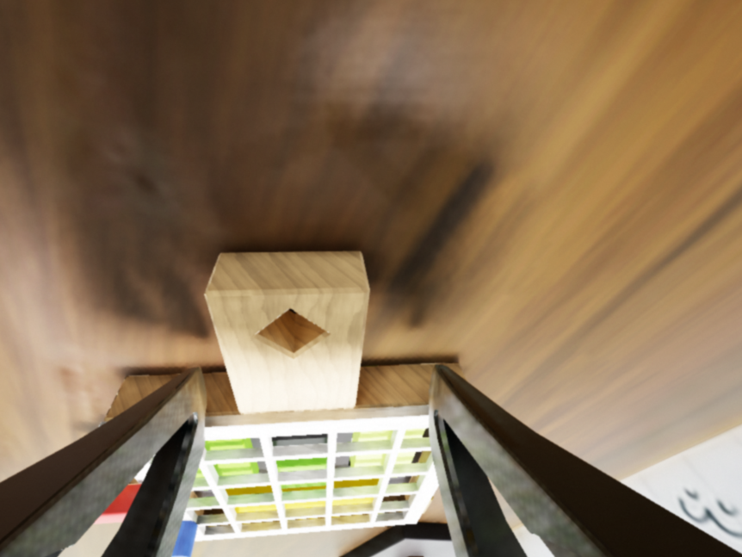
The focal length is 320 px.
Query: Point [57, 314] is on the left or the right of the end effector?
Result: Left.
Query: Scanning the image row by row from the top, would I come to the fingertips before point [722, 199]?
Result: No.
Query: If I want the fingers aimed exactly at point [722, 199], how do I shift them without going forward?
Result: Right 11.6 cm and up 5.2 cm.
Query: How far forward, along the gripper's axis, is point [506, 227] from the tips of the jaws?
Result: Around 1.3 cm.
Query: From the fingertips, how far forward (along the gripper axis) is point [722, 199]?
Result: Around 1.4 cm.
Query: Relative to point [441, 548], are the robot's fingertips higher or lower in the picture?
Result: Higher.
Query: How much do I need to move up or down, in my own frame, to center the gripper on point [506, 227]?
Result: Up 4.4 cm.
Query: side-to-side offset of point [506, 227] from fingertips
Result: Right 5.5 cm.
